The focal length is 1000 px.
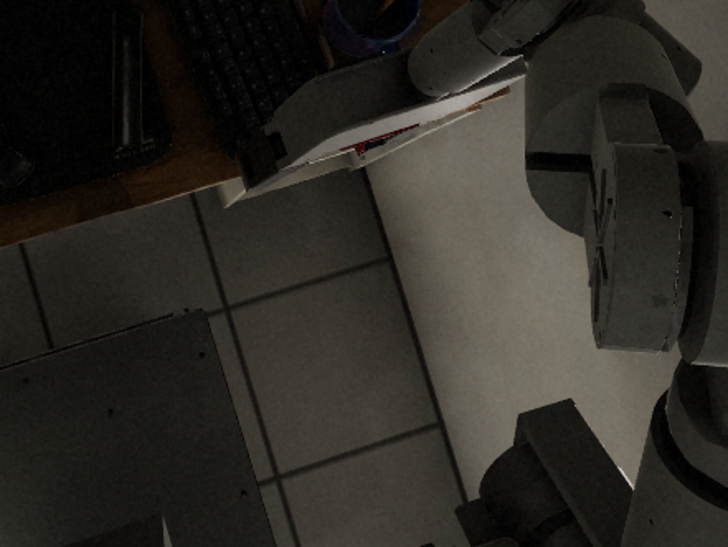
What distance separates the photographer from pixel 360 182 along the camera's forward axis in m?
1.824

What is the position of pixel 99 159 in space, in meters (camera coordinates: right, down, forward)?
(-0.270, -0.116, 0.996)

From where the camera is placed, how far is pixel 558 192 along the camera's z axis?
1.449 ft

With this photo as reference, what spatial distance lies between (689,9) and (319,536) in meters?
1.289

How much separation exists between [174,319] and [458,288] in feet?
1.415

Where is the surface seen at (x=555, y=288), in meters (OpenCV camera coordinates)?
(0.214, 0.016, 1.159)

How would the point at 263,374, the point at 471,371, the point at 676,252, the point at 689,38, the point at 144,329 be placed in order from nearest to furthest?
the point at 676,252
the point at 689,38
the point at 144,329
the point at 471,371
the point at 263,374

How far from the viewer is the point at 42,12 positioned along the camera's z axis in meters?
0.983

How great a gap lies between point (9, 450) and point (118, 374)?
175mm

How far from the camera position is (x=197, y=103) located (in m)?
1.021

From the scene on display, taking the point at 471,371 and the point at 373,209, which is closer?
the point at 471,371

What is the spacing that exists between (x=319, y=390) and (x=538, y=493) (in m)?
1.213

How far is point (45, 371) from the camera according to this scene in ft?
4.341

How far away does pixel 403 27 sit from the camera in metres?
1.026

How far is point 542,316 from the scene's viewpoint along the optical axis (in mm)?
1227

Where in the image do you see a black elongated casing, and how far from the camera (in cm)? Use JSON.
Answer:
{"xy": [126, 114], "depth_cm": 98.5}

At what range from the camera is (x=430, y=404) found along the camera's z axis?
185.1cm
